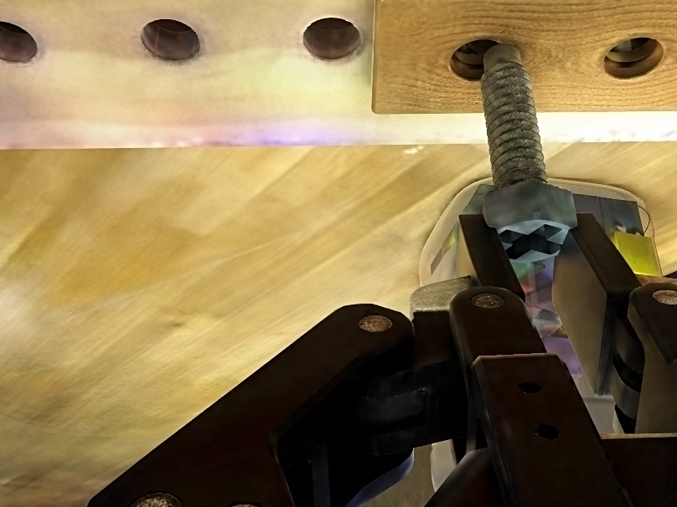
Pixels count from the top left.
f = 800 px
Q: Measure the grey toy bolt seen at (x=515, y=139) to the point at (x=441, y=407), straight line.
A: approximately 0.068 m
Q: Let me know whether the point at (x=567, y=98) is farther from the camera than 0.1 m.
A: yes
Q: How far back from the lens is the grey toy bolt seen at (x=515, y=139)?
A: approximately 0.170 m
Q: Estimate the camera's range to the point at (x=250, y=225).
A: approximately 0.500 m
Q: With the point at (x=386, y=360) as zero, what's the depth of the point at (x=498, y=66)?
A: approximately 0.063 m
Q: Roughly how far is the point at (x=540, y=155) from the point at (x=498, y=66) in the actual scene?
A: approximately 0.025 m
